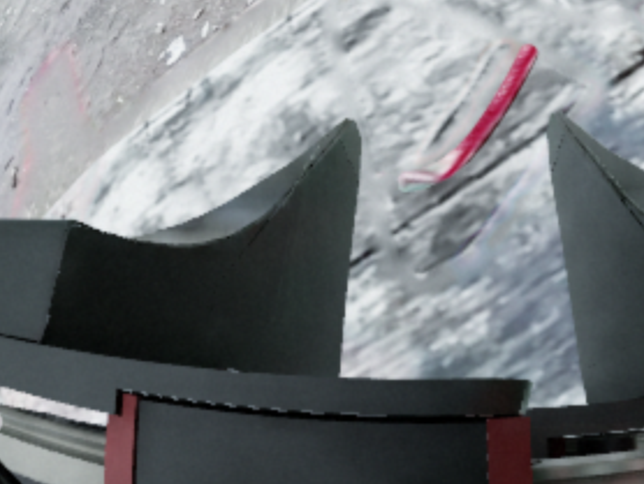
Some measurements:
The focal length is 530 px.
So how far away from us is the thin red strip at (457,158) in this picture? It's roughly 21.6 centimeters from the lens.
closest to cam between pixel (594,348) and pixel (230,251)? Pixel (230,251) is the nearer one.
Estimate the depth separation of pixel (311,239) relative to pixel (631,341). Pixel (311,239) is 3.6 centimeters farther back.
